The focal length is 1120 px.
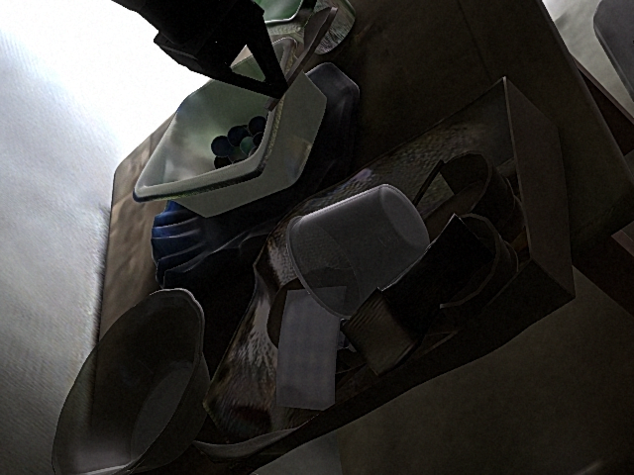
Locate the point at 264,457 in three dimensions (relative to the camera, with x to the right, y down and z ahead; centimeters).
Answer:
(-4.1, 17.2, 87.8)

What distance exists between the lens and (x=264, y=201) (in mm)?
1120

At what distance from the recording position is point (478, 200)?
2.550 ft

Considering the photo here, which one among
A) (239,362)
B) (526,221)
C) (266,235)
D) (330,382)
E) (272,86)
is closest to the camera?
(526,221)

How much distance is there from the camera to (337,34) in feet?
3.890

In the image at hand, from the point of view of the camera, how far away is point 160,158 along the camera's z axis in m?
1.181

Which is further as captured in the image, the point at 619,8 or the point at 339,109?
the point at 619,8

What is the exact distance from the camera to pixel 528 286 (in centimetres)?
71.6

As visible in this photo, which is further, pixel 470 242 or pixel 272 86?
pixel 272 86

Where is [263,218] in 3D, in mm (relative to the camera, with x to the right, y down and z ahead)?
(-53, -19, 1105)

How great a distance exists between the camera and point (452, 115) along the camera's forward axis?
82.9 cm

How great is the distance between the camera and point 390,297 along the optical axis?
30.94 inches

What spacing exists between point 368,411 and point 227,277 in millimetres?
309

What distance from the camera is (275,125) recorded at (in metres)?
1.046

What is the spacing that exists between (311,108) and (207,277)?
19.5 cm

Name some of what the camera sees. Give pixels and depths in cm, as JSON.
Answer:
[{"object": "round bowl", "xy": [105, 423], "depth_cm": 105.4}, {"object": "spoon", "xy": [315, 31], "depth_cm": 97.6}]

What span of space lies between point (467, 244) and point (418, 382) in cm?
10.4

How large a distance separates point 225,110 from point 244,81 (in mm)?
269
